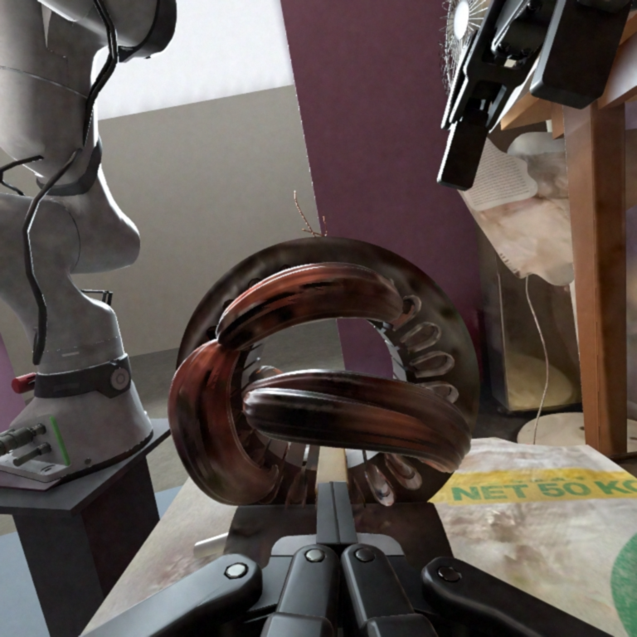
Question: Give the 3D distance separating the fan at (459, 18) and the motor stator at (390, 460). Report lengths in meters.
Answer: 1.090 meters

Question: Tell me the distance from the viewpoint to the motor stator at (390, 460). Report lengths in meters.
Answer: 0.152 meters

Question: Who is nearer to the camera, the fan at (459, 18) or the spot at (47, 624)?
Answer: the spot at (47, 624)

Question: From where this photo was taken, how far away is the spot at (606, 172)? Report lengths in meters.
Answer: 0.429 meters

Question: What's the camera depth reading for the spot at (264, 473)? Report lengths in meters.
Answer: 0.147 meters

